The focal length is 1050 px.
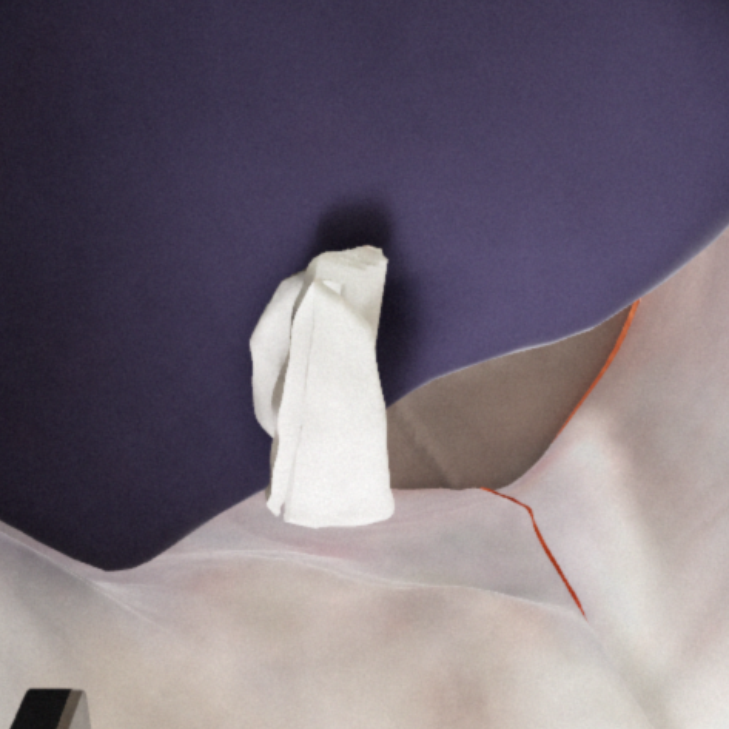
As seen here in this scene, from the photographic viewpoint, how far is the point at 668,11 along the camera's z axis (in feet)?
1.063

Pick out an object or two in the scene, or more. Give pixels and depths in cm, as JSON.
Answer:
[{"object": "small sock", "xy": [330, 460], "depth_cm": 30.3}]

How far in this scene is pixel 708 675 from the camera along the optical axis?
0.356 meters

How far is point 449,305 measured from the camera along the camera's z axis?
35.3 centimetres

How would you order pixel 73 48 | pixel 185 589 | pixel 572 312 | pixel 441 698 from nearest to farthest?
1. pixel 73 48
2. pixel 572 312
3. pixel 441 698
4. pixel 185 589

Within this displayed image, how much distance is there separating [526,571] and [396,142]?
0.804 feet

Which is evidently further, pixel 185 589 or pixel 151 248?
pixel 185 589

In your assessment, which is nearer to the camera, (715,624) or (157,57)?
(157,57)

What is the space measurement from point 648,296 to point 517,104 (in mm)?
294

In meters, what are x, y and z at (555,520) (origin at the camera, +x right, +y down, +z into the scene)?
(0.094, 0.077, 0.517)

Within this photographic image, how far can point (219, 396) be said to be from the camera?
1.052 ft

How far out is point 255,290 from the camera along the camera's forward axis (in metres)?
0.312

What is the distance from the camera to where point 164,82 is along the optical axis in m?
0.282

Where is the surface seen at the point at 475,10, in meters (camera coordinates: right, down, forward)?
(0.032, -0.102, 0.303)

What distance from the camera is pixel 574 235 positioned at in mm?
332

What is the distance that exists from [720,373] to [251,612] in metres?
0.234

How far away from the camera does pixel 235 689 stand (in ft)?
1.241

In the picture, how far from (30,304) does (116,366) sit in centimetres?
3.0
